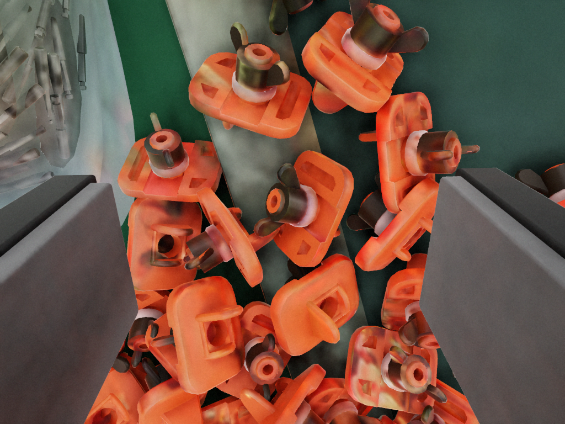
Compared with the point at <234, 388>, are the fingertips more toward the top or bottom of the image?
top
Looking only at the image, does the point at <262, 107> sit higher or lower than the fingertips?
higher
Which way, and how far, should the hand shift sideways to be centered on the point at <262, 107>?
4 mm left
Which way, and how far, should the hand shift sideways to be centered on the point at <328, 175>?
17 mm right
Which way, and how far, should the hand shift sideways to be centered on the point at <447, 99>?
57 mm right
